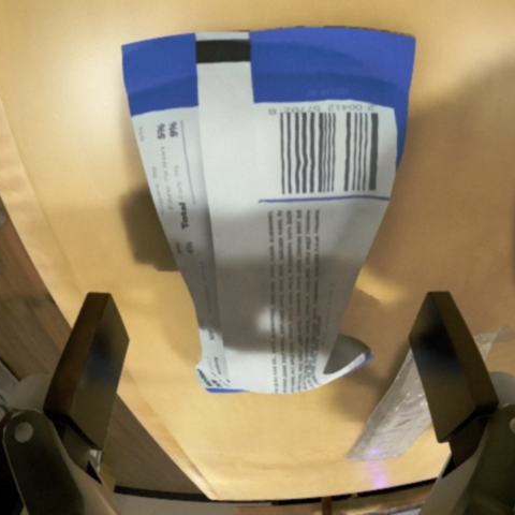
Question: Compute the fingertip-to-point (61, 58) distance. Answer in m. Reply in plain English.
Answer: From the fingertips, the distance to point (61, 58) comes to 0.090 meters.

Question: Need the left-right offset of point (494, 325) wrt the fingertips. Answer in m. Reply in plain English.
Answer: The side offset from the fingertips to point (494, 325) works out to 0.114 meters to the right.

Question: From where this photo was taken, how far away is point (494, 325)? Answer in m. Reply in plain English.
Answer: The range from the camera to point (494, 325) is 0.146 meters.

